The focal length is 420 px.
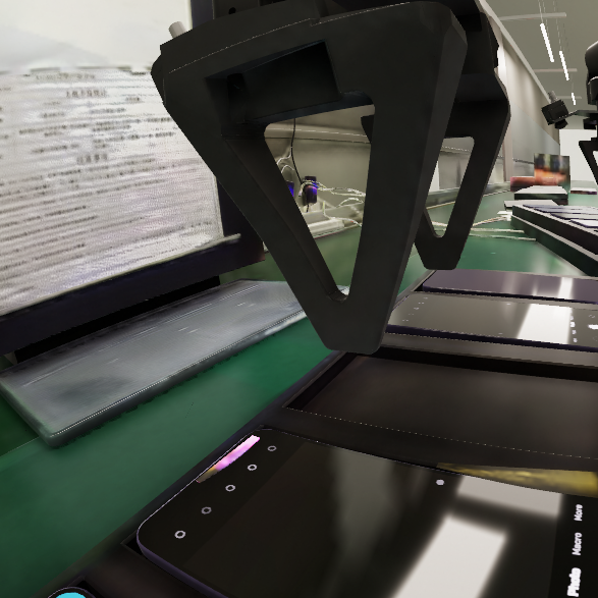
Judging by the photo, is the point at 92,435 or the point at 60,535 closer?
the point at 60,535

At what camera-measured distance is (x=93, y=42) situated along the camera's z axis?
325mm

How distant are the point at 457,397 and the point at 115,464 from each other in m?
0.175

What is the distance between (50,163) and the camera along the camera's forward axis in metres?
0.314

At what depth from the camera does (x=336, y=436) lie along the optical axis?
0.536 feet

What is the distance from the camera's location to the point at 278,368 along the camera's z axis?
0.914ft

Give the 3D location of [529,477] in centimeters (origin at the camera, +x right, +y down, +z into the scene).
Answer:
(7.7, 6.0, 11.8)

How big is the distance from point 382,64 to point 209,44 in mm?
39

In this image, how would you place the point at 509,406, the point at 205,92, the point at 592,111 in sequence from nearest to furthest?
the point at 205,92
the point at 509,406
the point at 592,111

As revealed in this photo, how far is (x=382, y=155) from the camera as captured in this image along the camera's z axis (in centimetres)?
7.4

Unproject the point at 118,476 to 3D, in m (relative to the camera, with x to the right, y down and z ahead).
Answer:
(-0.088, 0.083, 0.177)

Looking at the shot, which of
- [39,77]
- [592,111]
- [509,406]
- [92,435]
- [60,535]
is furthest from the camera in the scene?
[592,111]

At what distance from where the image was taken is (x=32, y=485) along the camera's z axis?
169mm

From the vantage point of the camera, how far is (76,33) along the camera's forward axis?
30.9cm

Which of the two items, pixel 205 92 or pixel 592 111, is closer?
pixel 205 92

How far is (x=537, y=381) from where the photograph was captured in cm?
19.5

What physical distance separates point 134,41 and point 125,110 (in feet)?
0.265

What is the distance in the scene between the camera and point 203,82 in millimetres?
81

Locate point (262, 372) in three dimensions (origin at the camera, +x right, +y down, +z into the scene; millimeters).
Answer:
(-24, 48, 275)

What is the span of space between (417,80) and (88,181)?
362 mm

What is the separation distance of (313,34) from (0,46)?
366mm

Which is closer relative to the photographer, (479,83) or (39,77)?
(479,83)

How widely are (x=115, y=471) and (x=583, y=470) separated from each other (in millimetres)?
203
